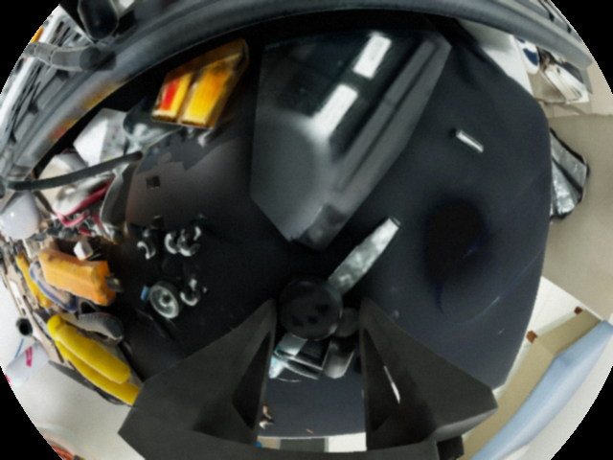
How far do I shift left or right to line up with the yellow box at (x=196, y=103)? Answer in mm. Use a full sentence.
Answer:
Laterally, the yellow box lies away from the gripper tips by 54 mm left.
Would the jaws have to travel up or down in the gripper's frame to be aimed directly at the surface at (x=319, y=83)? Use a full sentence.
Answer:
For pointing at the surface at (x=319, y=83), the required vertical shift in the gripper's frame is up.
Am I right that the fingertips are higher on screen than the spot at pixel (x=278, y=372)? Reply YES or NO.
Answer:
YES.
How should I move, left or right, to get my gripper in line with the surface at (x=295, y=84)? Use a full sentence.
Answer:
To bring the tool in line with the surface at (x=295, y=84), nudge it left.
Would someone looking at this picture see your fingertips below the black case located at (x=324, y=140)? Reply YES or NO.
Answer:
YES.
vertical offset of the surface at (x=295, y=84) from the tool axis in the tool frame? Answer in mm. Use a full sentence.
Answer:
For the arm to point straight at the surface at (x=295, y=84), its up/down shift in the gripper's own frame is 100 mm up.
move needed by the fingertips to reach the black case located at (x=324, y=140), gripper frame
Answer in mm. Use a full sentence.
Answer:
Seen from the gripper's frame, the fingertips reach the black case located at (x=324, y=140) by moving 1 mm right, 77 mm up and 8 mm forward.
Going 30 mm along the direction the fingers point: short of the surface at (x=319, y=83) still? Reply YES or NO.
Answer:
NO
